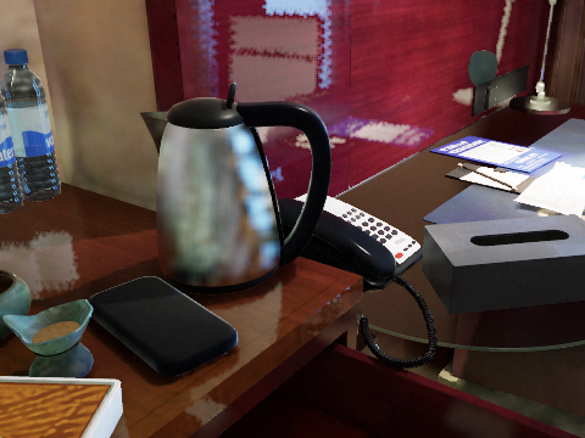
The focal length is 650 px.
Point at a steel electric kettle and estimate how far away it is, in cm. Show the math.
Pixel: (209, 192)
Endpoints: (230, 89), (255, 287)
Size in the image = √((255 - 230)² + (287 - 89)²) = 200 px
Real size ≈ 23.1 cm
Distance from the camera = focal length · real size / size in the image = 650 · 23.1 / 200 = 75.1 cm
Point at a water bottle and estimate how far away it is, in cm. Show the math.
Pixel: (24, 125)
Endpoints: (17, 64), (45, 200)
Size in the image = √((45 - 17)² + (200 - 64)²) = 139 px
Real size ≈ 20.8 cm
Distance from the camera = focal length · real size / size in the image = 650 · 20.8 / 139 = 97.3 cm
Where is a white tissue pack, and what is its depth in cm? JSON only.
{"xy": [568, 190], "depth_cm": 119.7}
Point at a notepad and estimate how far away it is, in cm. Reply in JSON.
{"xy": [513, 180], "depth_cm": 133.8}
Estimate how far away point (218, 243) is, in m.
0.729
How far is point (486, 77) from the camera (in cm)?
179.6
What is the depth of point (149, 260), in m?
0.837
